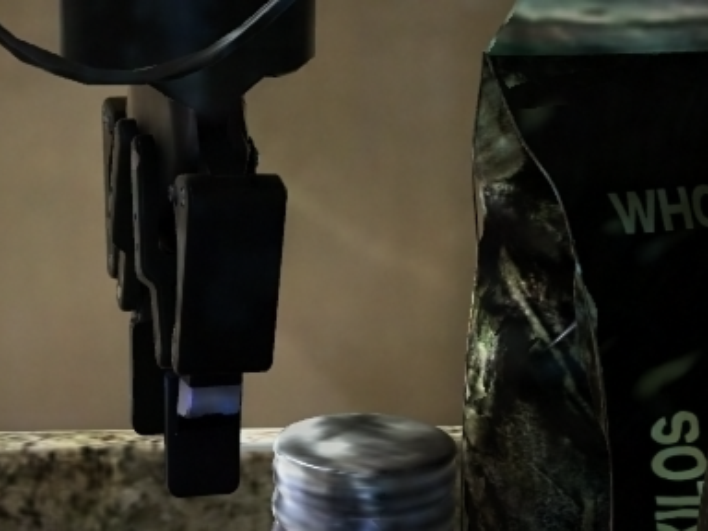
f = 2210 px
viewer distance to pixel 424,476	34.3 centimetres.
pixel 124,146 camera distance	65.8 centimetres.
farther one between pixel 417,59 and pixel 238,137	Pixel 417,59.
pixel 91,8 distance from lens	61.8 centimetres.
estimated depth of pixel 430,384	98.2 centimetres.
